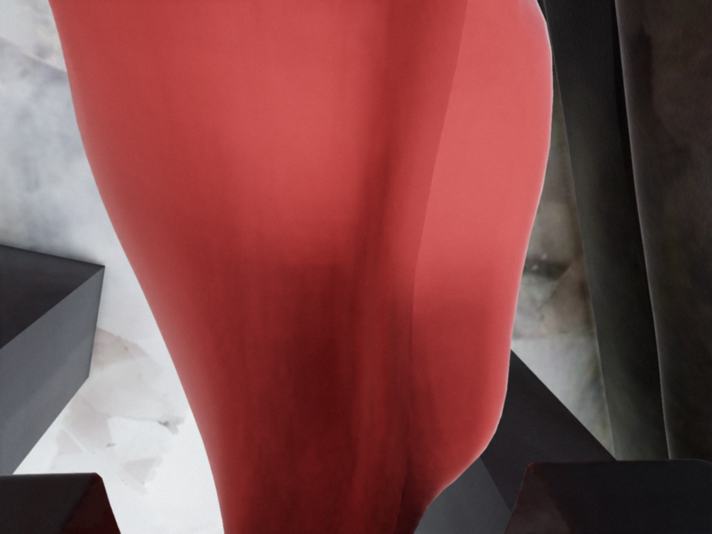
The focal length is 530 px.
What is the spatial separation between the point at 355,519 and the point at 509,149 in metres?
0.060

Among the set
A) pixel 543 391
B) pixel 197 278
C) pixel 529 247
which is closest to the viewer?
pixel 197 278

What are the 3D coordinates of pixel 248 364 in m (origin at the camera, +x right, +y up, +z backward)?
(-0.018, -0.016, -0.088)

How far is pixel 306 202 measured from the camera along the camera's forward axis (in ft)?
0.254

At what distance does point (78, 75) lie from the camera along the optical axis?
0.096 meters

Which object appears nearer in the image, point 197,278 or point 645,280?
point 197,278

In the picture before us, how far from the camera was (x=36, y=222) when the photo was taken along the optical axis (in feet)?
1.886

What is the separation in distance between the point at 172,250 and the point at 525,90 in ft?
0.210

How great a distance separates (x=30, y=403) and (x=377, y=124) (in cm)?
50.4

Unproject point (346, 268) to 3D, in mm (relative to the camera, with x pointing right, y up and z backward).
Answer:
(-1, 0, -81)

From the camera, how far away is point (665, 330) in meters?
0.392

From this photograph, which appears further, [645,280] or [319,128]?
[645,280]

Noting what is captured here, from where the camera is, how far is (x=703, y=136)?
0.298 metres

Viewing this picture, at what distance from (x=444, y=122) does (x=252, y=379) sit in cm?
5.2

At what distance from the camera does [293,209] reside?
0.078m

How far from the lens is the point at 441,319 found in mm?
75

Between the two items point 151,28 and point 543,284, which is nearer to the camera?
point 151,28

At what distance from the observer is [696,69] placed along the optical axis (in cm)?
29.0

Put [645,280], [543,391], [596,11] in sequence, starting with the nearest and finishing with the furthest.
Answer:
1. [596,11]
2. [645,280]
3. [543,391]

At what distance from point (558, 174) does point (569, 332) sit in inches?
8.20

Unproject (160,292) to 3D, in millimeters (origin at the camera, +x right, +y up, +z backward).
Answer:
(-40, -5, -109)

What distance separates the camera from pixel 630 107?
1.170 feet

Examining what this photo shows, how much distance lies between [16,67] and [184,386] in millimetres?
557
